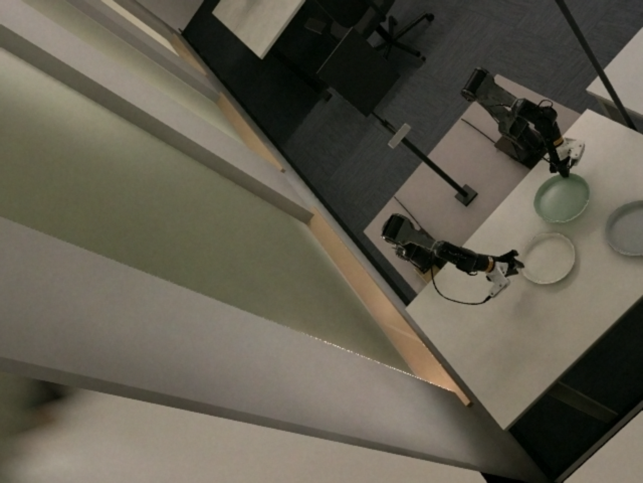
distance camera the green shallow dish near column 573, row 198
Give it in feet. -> 5.9
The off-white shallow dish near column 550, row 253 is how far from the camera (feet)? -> 5.9
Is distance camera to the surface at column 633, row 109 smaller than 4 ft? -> No.
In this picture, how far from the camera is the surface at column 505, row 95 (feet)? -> 5.6
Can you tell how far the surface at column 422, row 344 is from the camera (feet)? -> 8.1
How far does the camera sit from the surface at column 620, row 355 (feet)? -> 7.3
